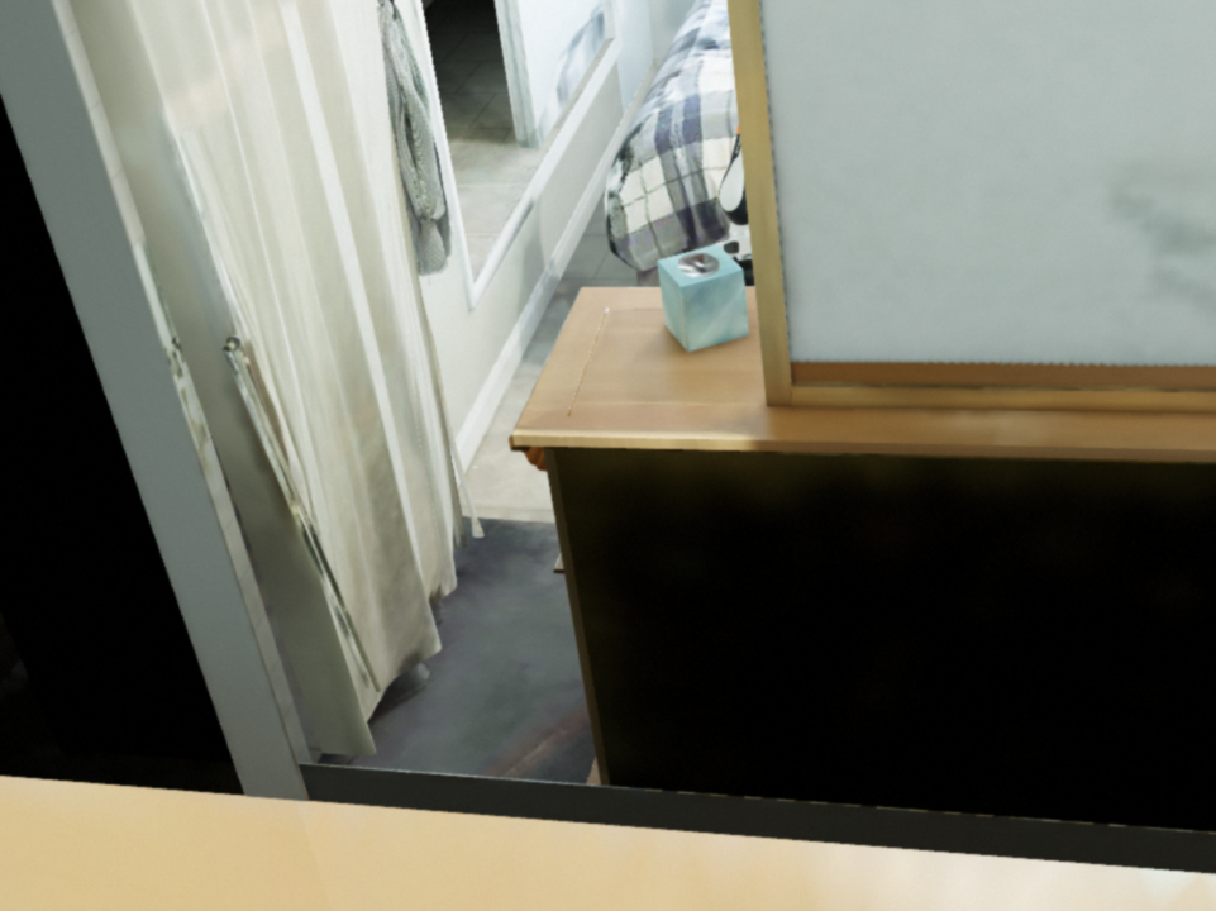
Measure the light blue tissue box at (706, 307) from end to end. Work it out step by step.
True span ≈ 16.3 cm
Edges: (691, 251), (716, 344)
Apparent span = √((716 − 691)² + (344 − 251)²) = 96 px
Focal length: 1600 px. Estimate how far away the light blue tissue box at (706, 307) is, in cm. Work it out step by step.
Distance = focal length × true span ÷ apparent span = 1600 × 16.3 ÷ 96 = 271.7 cm
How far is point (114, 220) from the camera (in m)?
2.463
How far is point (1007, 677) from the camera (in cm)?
263.1
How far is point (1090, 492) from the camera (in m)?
2.391
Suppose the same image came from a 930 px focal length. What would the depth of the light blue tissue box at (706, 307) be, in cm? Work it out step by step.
Distance = focal length × true span ÷ apparent span = 930 × 16.3 ÷ 96 = 157.9 cm
